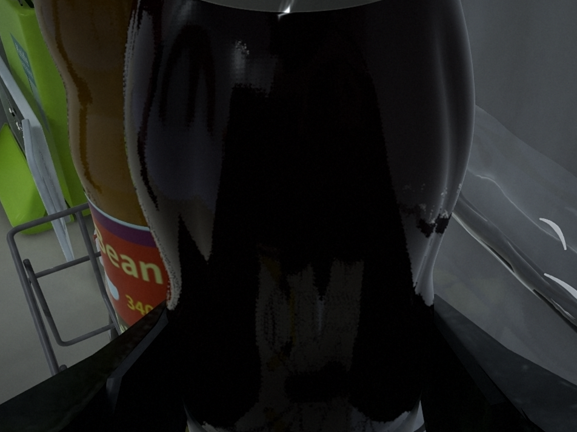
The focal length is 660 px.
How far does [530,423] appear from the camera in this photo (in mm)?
78

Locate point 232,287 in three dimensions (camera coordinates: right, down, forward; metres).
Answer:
(-0.008, 0.010, 0.090)

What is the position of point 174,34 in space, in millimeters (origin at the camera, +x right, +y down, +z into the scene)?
(-13, -20, 73)

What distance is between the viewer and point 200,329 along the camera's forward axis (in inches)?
4.18

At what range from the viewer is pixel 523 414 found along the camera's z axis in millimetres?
80

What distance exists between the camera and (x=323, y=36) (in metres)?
0.069

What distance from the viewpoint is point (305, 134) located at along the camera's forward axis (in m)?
0.072

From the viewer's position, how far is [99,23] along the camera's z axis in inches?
4.91

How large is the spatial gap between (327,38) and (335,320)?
1.72 inches

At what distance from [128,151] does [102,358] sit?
0.036 meters

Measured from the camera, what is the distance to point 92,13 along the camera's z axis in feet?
0.406

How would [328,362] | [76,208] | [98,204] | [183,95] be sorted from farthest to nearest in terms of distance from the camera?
[76,208]
[98,204]
[328,362]
[183,95]

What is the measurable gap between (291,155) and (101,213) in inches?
4.06

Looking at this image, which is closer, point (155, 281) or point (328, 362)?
point (328, 362)

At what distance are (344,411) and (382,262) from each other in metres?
0.035

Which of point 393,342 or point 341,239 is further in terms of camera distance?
point 393,342

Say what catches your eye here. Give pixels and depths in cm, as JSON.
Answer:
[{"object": "grey wire rack", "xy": [54, 363], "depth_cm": 18.0}]

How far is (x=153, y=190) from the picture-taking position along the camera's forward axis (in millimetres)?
86
